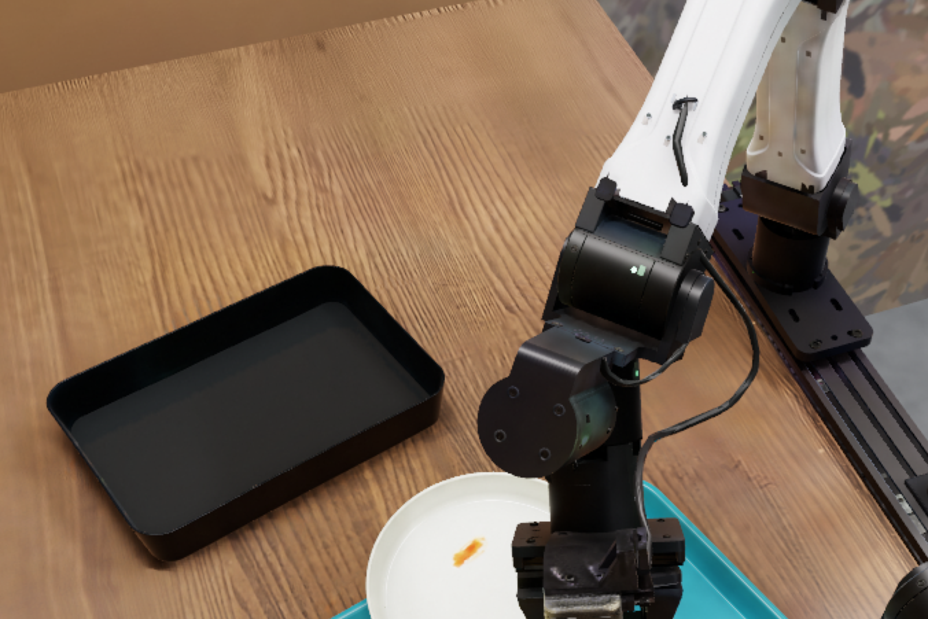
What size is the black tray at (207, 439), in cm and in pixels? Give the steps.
Actual size ≈ 26.7 cm
Edge pixels: (100, 481), (399, 322)
Size in the image = √((399 − 100)² + (481 − 322)²) = 339 px
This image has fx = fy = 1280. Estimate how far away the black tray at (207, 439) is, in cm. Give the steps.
Depth = focal length × actual size / size in the image = 1280 × 26.7 / 339 = 100.8 cm
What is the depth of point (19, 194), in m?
1.207
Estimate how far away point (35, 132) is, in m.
1.266
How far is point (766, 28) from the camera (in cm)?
70.6
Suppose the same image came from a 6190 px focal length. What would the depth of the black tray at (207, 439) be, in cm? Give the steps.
Depth = focal length × actual size / size in the image = 6190 × 26.7 / 339 = 487.5 cm
